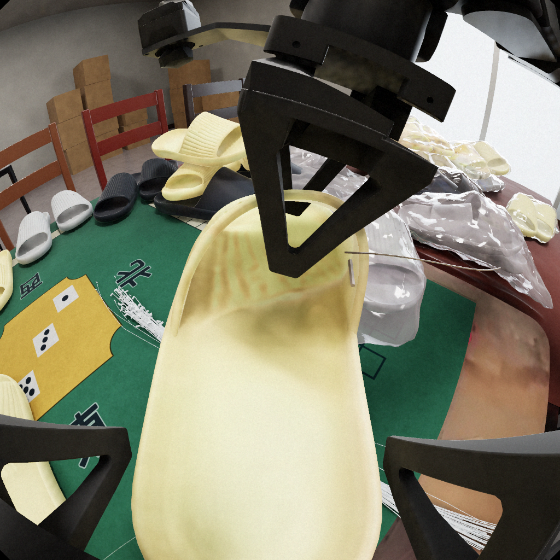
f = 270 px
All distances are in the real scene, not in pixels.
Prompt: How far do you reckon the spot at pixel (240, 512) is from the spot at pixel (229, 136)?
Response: Best guess: 539mm.

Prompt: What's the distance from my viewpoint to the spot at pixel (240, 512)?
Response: Its depth is about 68mm.

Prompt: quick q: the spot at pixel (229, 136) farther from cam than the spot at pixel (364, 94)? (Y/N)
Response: Y

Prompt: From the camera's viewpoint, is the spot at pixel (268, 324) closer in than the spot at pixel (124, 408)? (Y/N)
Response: Y

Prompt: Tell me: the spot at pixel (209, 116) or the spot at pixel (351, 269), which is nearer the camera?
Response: Closer: the spot at pixel (351, 269)

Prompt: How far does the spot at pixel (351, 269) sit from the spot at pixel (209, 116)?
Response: Approximately 469mm.

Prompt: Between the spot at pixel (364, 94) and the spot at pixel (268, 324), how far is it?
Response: approx 152mm

